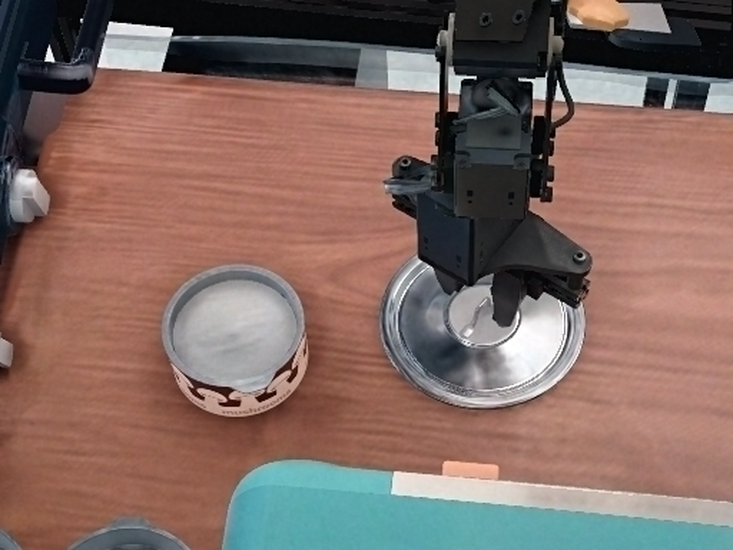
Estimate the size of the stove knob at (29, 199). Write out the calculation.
Actual size ≈ 2.6 cm
Edge pixels: (29, 170), (29, 222)
Size in pixels = 222 − 170 = 52 px
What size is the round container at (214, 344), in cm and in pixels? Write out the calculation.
Actual size ≈ 7.3 cm
Edge pixels: (234, 265), (234, 416)
Size in pixels = 416 − 265 = 151 px
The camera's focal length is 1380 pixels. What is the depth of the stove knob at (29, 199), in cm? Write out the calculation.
Depth = focal length × actual size / size in pixels = 1380 × 2.6 / 52 = 69.0 cm
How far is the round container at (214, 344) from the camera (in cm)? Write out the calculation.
Depth = focal length × actual size / size in pixels = 1380 × 7.3 / 151 = 66.7 cm
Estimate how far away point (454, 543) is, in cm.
45.4
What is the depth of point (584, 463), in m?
0.633
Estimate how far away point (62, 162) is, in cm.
74.6
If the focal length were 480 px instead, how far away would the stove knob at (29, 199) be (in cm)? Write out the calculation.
Depth = focal length × actual size / size in pixels = 480 × 2.6 / 52 = 24.0 cm
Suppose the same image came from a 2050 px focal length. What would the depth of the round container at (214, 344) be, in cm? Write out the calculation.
Depth = focal length × actual size / size in pixels = 2050 × 7.3 / 151 = 99.1 cm
